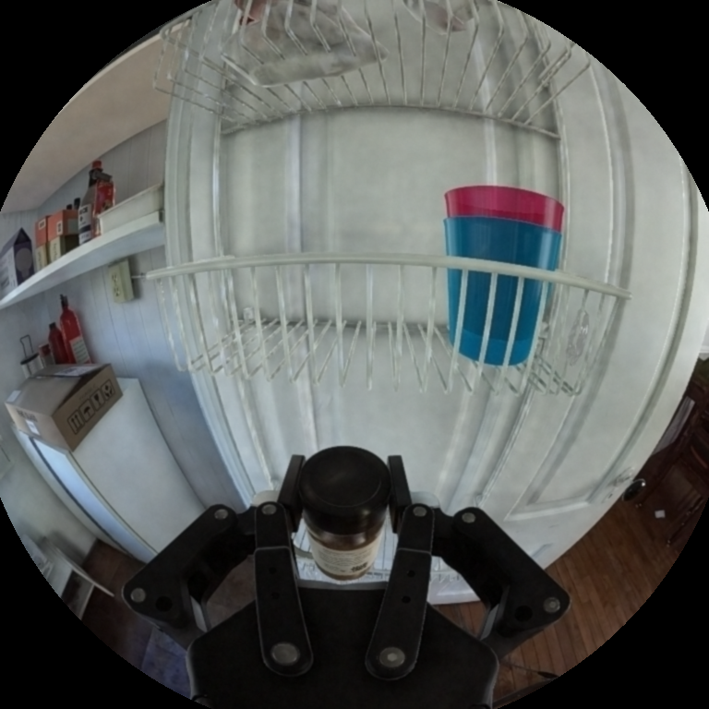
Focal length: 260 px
Operator: Report the depth value at the red container at 78,353.
1. 57.9 centimetres
2. 120.1 centimetres
3. 13.4 centimetres
4. 27.9 centimetres
Robot: 1
Operator: Report the depth value at the brown cardboard box at 62,415.
1. 33.7 centimetres
2. 231.6 centimetres
3. 121.8 centimetres
4. 64.1 centimetres
Robot: 1
Operator: Report the depth value at the pink cup at 490,198.
1. 4.6 centimetres
2. 10.1 centimetres
3. 2.1 centimetres
4. 1.0 centimetres
Robot: 2
Operator: Report the depth value at the surface at 192,476.
1. 20.5 centimetres
2. 88.5 centimetres
3. 183.9 centimetres
4. 42.5 centimetres
Robot: 2
Operator: Report the depth value at the surface at 570,250.
1. 2.6 centimetres
2. 4.9 centimetres
3. 17.4 centimetres
4. 9.2 centimetres
Robot: 3
Operator: Report the depth value at the surface at 284,222.
1. 44.2 centimetres
2. 20.7 centimetres
Robot: 2
Operator: Distance of the surface at 438,546 from the lens?
1. 1.9 centimetres
2. 1.0 centimetres
3. 4.0 centimetres
4. 8.1 centimetres
Robot: 4
Operator: Estimate the camera's range to the surface at 614,407.
1. 13.1 centimetres
2. 23.1 centimetres
3. 7.4 centimetres
Robot: 2
